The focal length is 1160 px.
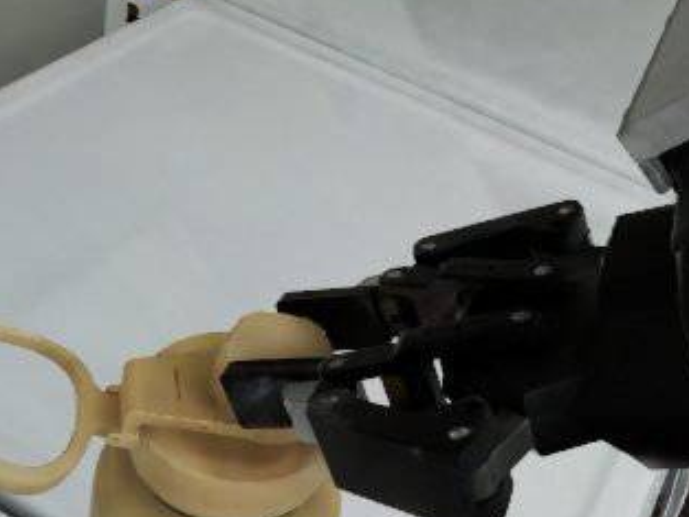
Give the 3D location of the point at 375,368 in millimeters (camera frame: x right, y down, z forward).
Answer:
(9, 32, 337)

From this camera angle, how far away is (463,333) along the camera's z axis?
0.329 m

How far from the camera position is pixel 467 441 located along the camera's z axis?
0.290m

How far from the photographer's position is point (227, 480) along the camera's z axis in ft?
1.218

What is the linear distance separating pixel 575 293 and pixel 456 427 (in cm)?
6.8

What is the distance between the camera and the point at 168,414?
378 millimetres

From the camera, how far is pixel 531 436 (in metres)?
0.307

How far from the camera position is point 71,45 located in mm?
1359

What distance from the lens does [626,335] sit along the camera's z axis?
0.296 m

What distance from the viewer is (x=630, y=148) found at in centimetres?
22.1

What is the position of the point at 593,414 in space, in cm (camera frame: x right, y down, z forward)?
(6.5, 4.1, 30.3)

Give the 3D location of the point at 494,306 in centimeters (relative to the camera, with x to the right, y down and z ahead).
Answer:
(4.5, 1.5, 35.1)

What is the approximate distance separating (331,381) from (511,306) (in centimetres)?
5.8

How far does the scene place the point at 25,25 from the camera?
1.263 meters

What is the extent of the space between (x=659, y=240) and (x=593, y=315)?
0.112 ft
